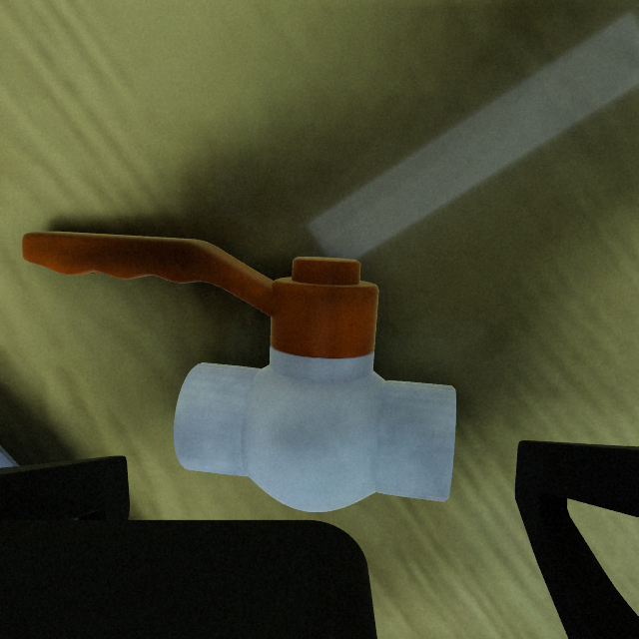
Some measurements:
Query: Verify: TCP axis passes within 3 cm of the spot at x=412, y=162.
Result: no
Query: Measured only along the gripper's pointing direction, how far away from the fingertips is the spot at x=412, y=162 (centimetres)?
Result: 3.1
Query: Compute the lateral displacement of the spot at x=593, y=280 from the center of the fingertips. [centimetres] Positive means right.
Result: 7.1
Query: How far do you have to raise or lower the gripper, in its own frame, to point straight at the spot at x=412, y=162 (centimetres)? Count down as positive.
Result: -7.1
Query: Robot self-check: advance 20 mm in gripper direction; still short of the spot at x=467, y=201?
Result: yes
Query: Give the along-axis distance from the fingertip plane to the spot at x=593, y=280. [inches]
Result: 1.1
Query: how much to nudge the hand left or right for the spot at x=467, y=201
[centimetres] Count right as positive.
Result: 3.8
